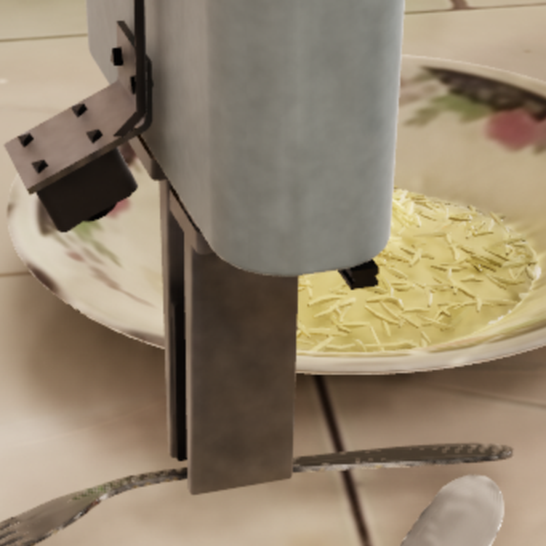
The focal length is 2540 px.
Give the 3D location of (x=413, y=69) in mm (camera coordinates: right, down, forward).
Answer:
(52, -75, 944)

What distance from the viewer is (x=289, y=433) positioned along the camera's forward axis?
706 millimetres

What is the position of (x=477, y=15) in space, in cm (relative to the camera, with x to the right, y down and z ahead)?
(8.6, -10.8, 107.2)

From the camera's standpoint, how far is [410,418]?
798 millimetres

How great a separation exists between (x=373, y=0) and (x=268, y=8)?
0.025 meters

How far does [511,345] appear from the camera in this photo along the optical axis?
76.7 centimetres

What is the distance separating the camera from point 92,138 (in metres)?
0.648

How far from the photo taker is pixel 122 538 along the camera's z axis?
742 millimetres

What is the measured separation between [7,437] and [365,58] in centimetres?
25.5

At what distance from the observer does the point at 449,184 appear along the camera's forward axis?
2.997 feet

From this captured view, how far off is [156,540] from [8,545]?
0.198 ft

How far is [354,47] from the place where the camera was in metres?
0.578

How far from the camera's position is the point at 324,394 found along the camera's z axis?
2.660 ft

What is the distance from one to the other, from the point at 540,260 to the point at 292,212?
0.282 m

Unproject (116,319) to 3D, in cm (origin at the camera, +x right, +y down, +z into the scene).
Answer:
(-4.8, 1.4, 78.3)

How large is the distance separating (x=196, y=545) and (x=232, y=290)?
0.325ft

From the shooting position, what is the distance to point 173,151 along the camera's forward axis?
636 millimetres
